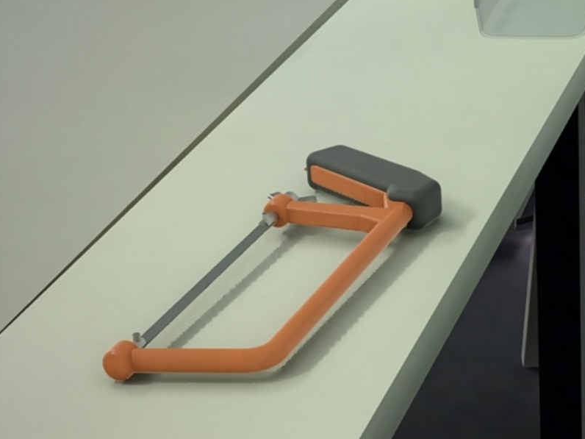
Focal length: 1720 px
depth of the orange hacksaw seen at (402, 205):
34.9 inches
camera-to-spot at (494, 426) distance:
85.7 inches
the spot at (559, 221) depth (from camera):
60.4 inches
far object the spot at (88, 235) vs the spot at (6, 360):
The spot at (88, 235)
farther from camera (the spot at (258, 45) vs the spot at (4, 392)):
The spot at (258, 45)
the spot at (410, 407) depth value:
88.1 inches
